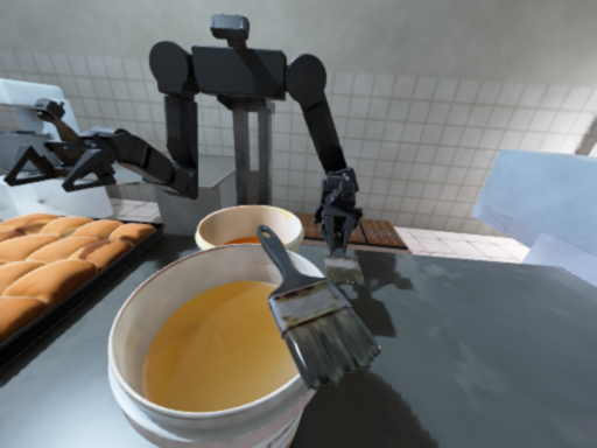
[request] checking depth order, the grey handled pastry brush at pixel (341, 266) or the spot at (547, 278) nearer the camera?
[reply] the grey handled pastry brush at pixel (341, 266)
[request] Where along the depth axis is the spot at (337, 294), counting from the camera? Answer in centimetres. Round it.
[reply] 18 centimetres
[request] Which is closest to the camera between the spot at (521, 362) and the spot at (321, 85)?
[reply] the spot at (521, 362)
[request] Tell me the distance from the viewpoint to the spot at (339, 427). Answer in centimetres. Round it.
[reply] 26 centimetres
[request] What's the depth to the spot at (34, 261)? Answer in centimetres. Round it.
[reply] 42 centimetres
